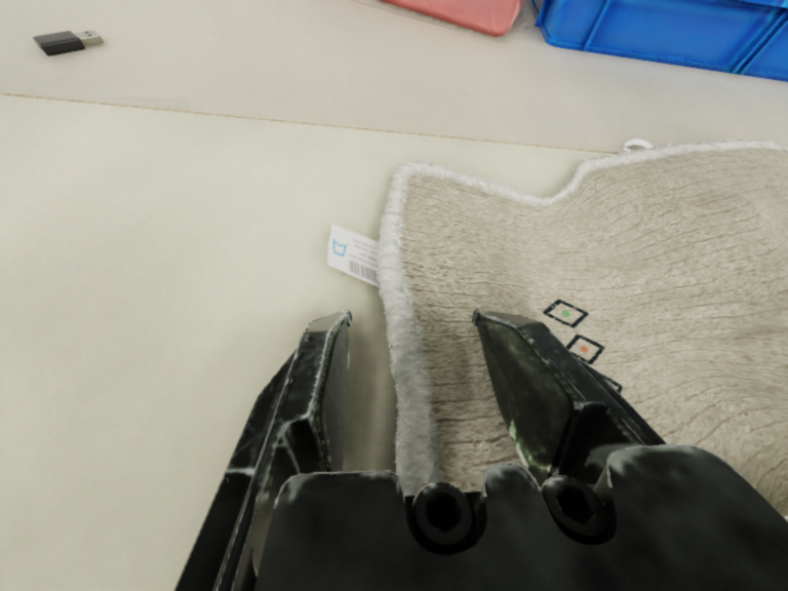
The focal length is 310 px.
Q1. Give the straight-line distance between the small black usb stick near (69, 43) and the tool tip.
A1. ~30.9 cm

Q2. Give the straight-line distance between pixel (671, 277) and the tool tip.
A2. ~11.1 cm

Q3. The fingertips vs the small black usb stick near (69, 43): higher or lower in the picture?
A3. lower

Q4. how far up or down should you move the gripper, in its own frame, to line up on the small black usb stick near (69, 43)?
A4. 10.5 cm up

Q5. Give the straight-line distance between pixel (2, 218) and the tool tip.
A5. ~18.0 cm

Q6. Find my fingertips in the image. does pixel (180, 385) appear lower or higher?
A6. lower

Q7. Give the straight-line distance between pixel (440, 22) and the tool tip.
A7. ~35.8 cm

